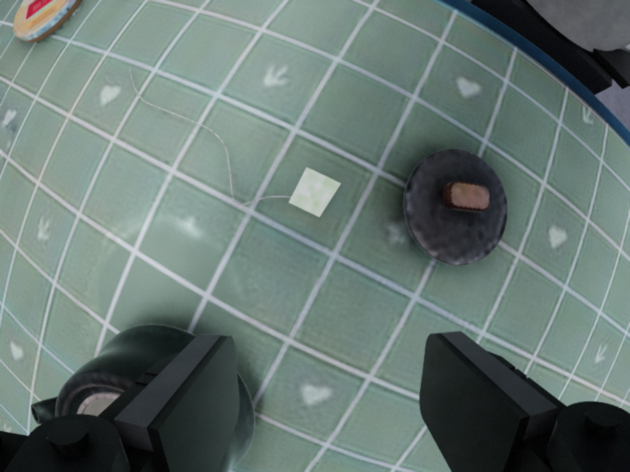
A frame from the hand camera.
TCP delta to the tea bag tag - left 0.2 cm, then up 4.9 cm, then forward 10.4 cm
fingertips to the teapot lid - right 6.7 cm, then up 2.7 cm, then forward 9.0 cm
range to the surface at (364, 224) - 16.6 cm
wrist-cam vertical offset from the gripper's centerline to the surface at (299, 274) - up 0.5 cm
